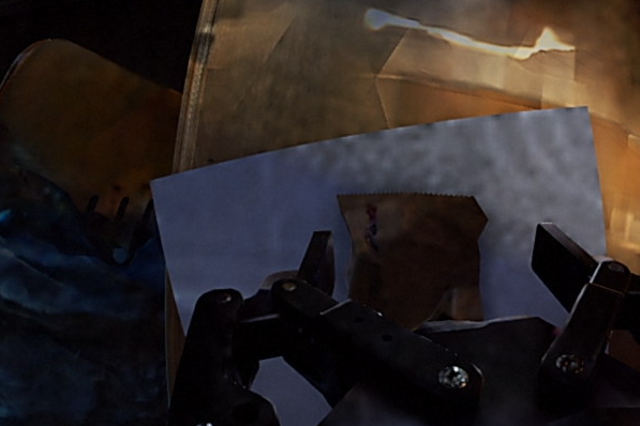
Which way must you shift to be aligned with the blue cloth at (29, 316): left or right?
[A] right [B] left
B
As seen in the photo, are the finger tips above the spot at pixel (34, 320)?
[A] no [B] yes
B
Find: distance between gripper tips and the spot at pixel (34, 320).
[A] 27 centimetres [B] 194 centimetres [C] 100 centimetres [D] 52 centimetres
A
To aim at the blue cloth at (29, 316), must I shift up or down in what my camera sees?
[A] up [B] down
B
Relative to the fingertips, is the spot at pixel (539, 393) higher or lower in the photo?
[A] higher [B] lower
B
